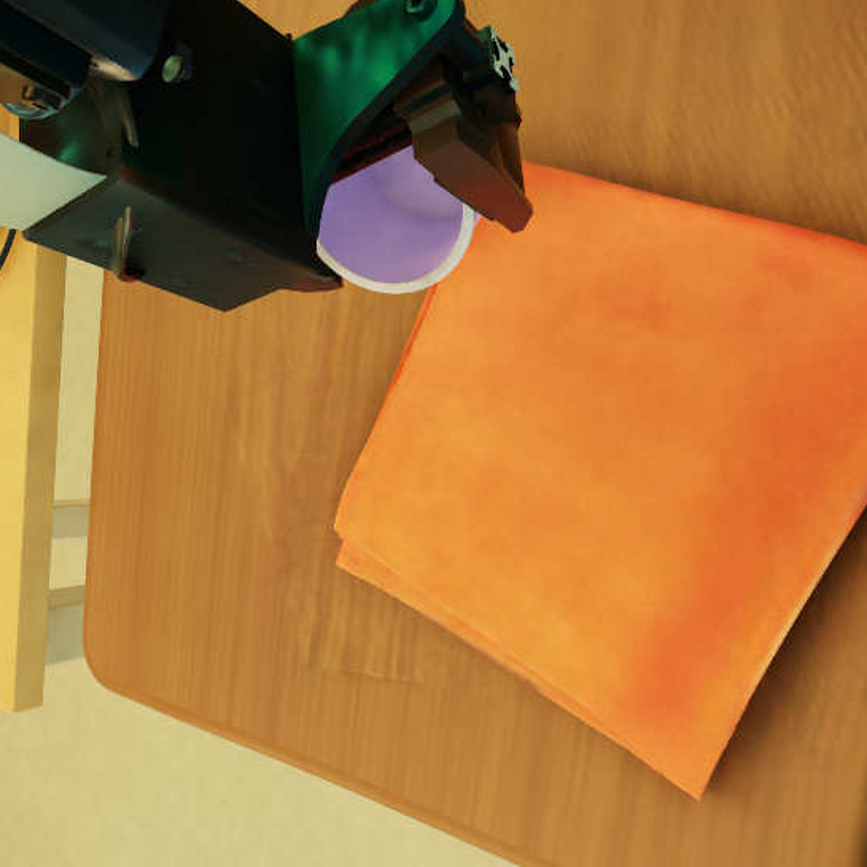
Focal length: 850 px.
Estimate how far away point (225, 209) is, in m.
0.146
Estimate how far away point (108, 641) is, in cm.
40.1
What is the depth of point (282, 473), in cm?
33.4
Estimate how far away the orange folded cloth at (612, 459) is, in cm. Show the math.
True span: about 14.8 cm
Opposite edges: (496, 661), (754, 216)
Apparent span = sqrt((754 - 496)^2 + (661 - 216)^2) = 514 px
Depth = focal length * true span / apparent span = 850 * 14.8 / 514 = 24.5 cm
